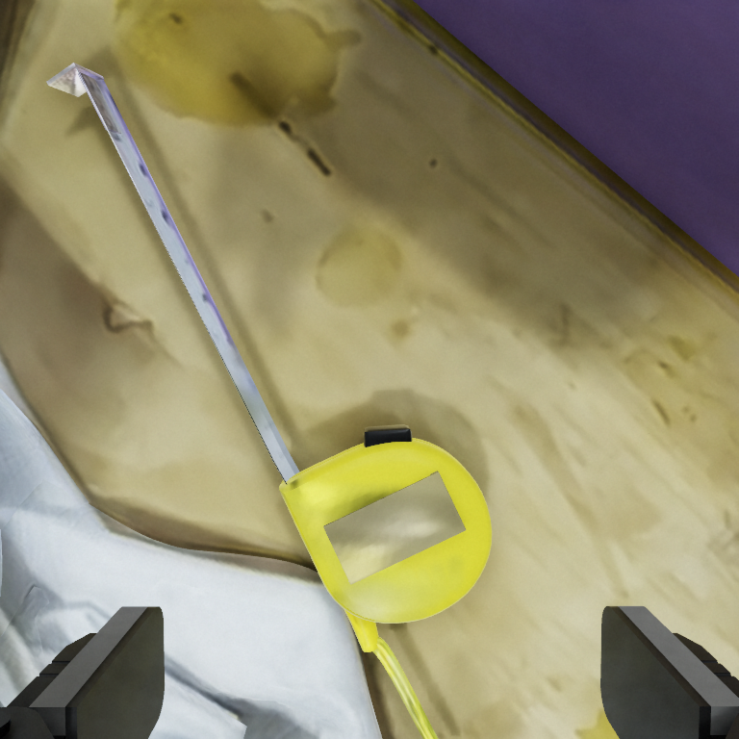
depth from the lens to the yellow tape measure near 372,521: 20 centimeters
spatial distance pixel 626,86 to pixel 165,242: 15 centimeters
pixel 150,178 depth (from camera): 22 centimeters
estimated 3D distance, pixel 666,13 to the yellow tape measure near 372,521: 15 centimeters
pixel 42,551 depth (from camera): 21 centimeters
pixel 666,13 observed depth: 15 centimeters
